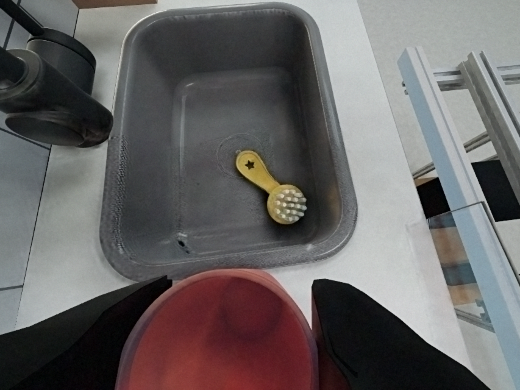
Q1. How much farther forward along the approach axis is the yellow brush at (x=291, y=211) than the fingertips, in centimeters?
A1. 12.5cm.

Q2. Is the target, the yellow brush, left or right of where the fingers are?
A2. Pretty sure it's right.

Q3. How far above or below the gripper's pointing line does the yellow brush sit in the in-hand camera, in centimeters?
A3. 2.9cm up relative to the gripper axis.

